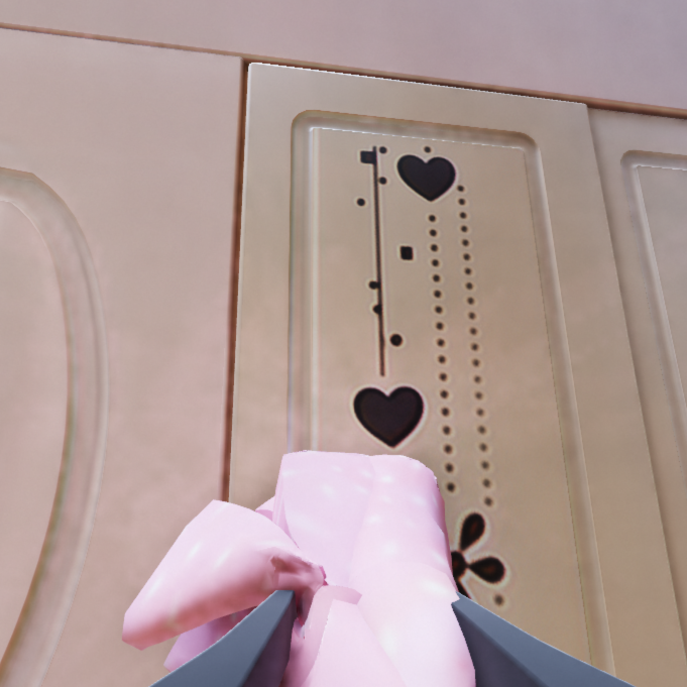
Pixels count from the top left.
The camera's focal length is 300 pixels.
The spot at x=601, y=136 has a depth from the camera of 7.9 in.
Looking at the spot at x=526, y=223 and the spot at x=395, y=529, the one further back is the spot at x=526, y=223.
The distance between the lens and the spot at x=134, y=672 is 4.2 in.
